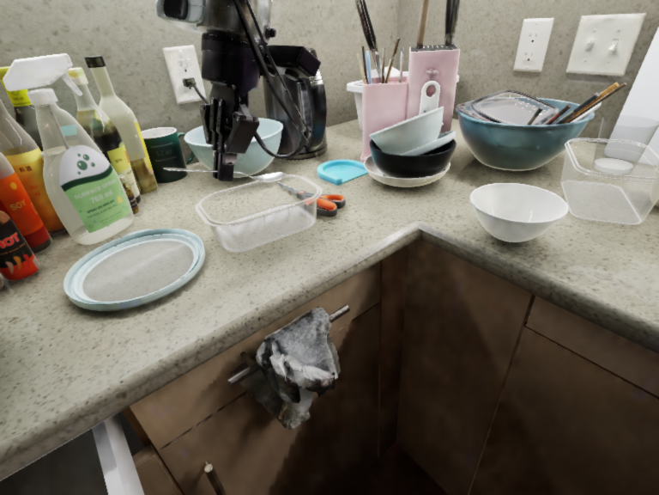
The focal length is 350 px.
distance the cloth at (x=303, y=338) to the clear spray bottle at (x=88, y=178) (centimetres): 42.2
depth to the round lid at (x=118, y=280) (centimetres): 50.1
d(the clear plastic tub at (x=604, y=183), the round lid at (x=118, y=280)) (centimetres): 72.2
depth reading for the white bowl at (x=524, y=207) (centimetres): 55.6
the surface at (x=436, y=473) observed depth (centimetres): 92.4
